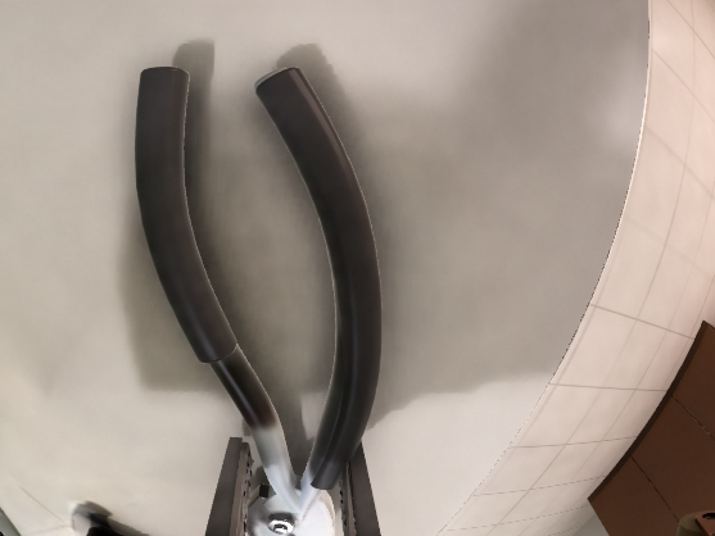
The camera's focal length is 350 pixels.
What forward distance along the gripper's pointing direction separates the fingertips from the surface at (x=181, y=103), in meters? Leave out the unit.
0.015

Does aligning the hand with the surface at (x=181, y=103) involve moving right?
No

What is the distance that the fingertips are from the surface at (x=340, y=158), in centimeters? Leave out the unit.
9.7

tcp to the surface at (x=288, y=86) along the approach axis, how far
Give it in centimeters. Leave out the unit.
1.1

